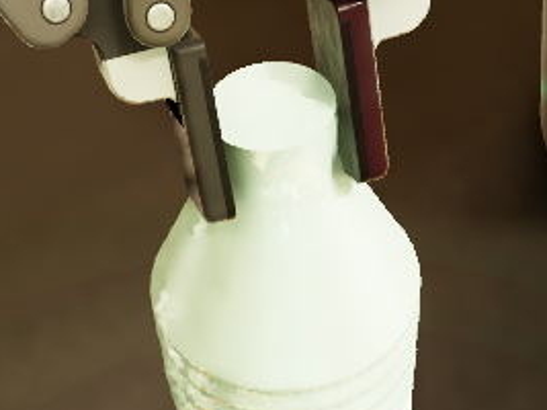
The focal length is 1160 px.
How far is the bottle at pixel 267,329 located from point 183,316 in metres? Answer in JSON. -> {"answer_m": 0.022}
Depth of the bottle at pixel 267,329 from the viewer in metres? Answer in JSON. -> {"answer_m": 0.252}
If you measured from the camera, would point 183,316 or point 27,351 be closer? Answer in JSON. -> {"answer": "point 183,316"}
How much more remote from the camera is point 35,232 than point 334,349 in metres? Answer in JSON. -> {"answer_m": 0.314}
Measure how far point 334,349 and point 27,351 are from each other. (in metres) Answer in JSON. -> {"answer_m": 0.295}
